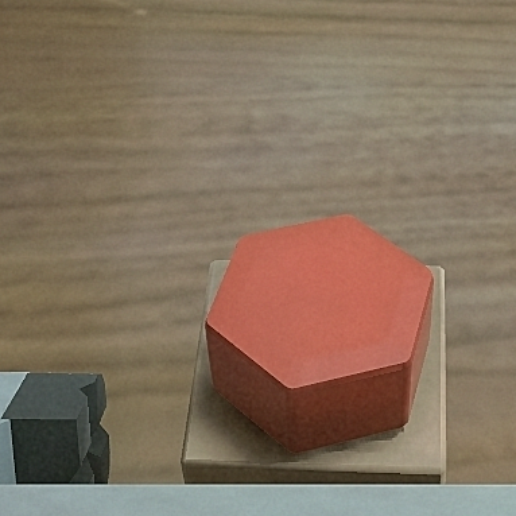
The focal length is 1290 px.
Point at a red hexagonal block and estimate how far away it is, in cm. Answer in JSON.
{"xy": [280, 344], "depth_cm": 13.7}
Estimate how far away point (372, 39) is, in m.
0.29
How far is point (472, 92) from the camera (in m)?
0.27
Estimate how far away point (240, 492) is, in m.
0.12
